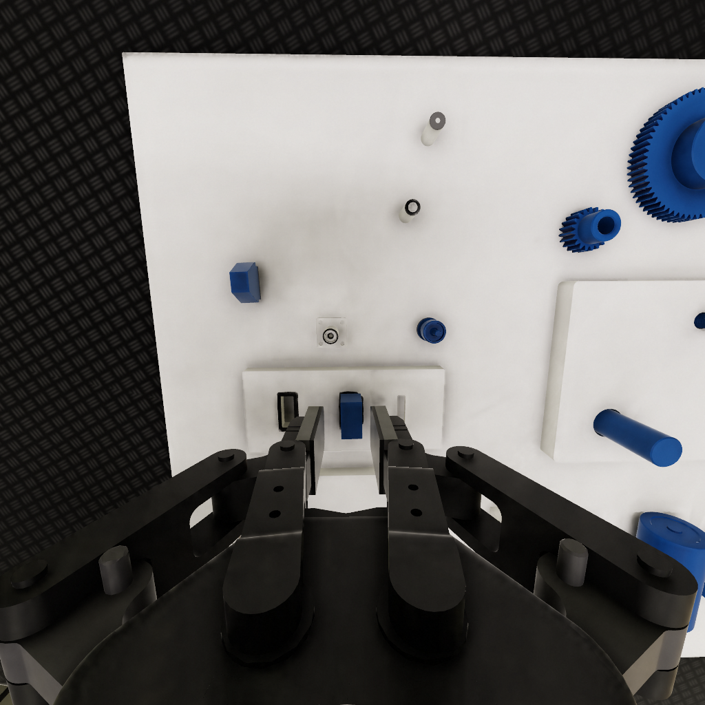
Q: Checking: how far is the blue peg at pixel (644, 437) from my camera right now?
A) 11 inches
B) 4 inches
C) 20 inches
D) 6 inches
A: D)
Q: Tell me the distance from the viewpoint to the small blue connector at pixel (434, 328).
A) 66 inches
B) 7 inches
C) 15 inches
D) 31 inches
A: B)
Q: Work out how far the small blue gear at pixel (601, 230) is from the camera's viewpoint.
A) 14 inches
B) 7 inches
A: B)
Q: Q: distance between the small blue connector at pixel (434, 328) and the blue peg at pixel (644, 437)?
A) 3 inches
B) 5 inches
A: B)
